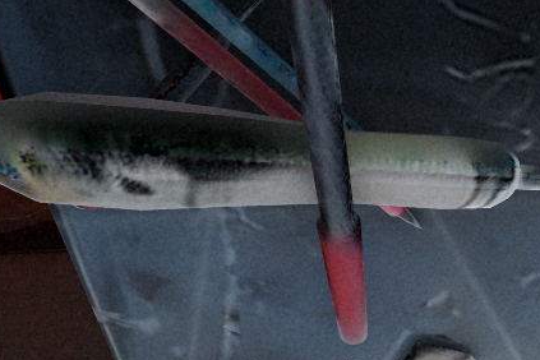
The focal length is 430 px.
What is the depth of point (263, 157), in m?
0.13
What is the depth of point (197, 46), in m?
0.13
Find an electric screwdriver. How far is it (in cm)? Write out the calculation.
Location: (240, 157)
Opposite edges: (146, 210), (153, 99)
Span in pixels = sqrt((153 - 146)**2 + (210 - 99)**2) = 111 px
True span ~ 3.4 cm
Distance from the camera = focal length * true span / span in pixels = 430 * 3.4 / 111 = 13.2 cm
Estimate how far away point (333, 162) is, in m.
0.12
